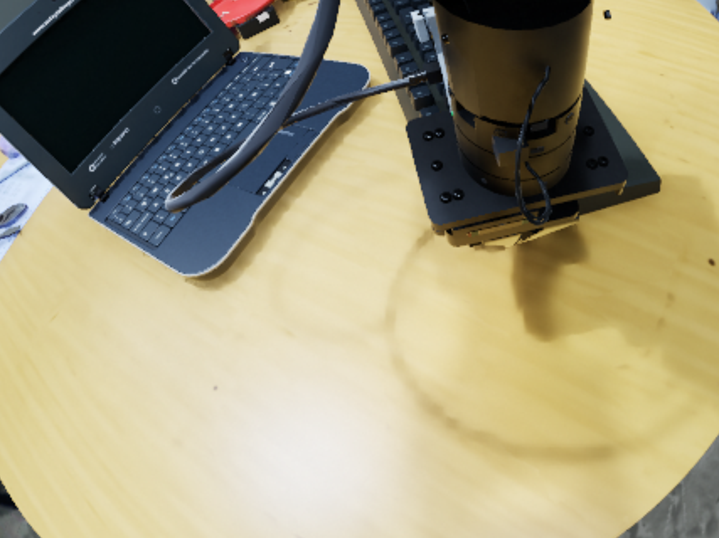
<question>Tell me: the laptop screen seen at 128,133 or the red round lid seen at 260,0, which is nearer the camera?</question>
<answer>the laptop screen</answer>
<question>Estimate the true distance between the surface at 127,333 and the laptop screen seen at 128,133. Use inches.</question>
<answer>around 8.5 inches</answer>
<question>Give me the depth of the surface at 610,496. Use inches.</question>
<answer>around 9.4 inches</answer>
